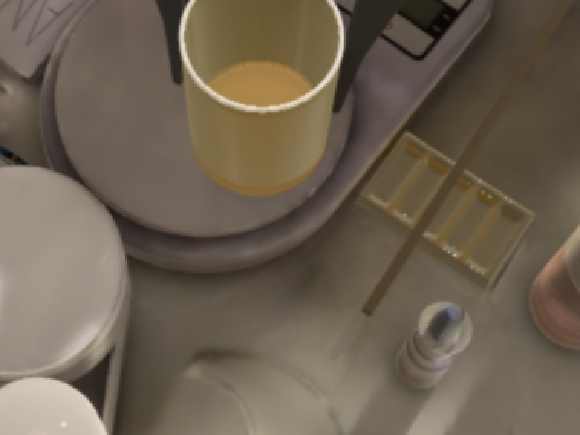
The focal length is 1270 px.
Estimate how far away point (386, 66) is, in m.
0.658
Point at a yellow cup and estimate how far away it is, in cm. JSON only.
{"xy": [273, 129], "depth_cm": 51.8}
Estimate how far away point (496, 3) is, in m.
0.703
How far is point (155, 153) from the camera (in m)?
0.624
